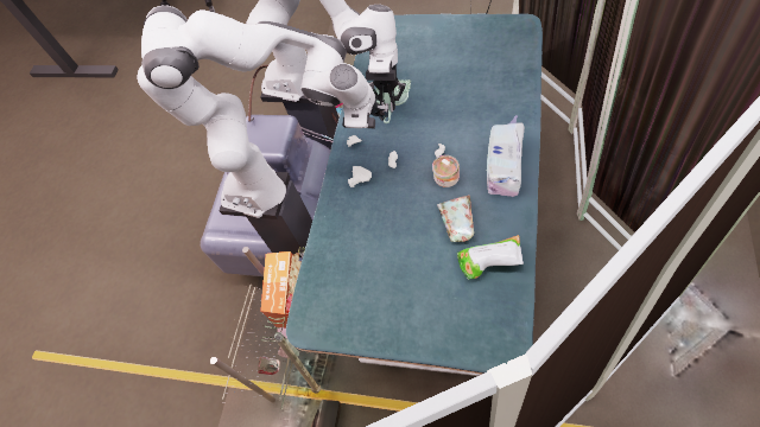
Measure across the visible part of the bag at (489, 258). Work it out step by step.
Real size ≈ 18.3 cm
Endpoints: (459, 266), (521, 250)
Size in pixels = √((521 − 459)² + (266 − 250)²) = 64 px
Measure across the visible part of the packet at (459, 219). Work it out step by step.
Real size ≈ 8.7 cm
Endpoints: (445, 224), (472, 215)
Size in pixels = √((472 − 445)² + (224 − 215)²) = 28 px
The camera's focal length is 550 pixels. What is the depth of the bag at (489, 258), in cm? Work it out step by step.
Depth = focal length × real size / size in pixels = 550 × 18.3 / 64 = 157.3 cm
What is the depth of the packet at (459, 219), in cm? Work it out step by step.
Depth = focal length × real size / size in pixels = 550 × 8.7 / 28 = 170.9 cm
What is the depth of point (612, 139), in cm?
189.4
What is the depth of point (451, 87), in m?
2.00
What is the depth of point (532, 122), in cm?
186.5
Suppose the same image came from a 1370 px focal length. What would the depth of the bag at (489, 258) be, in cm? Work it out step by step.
Depth = focal length × real size / size in pixels = 1370 × 18.3 / 64 = 391.7 cm
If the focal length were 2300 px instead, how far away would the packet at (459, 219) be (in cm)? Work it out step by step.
Depth = focal length × real size / size in pixels = 2300 × 8.7 / 28 = 714.6 cm
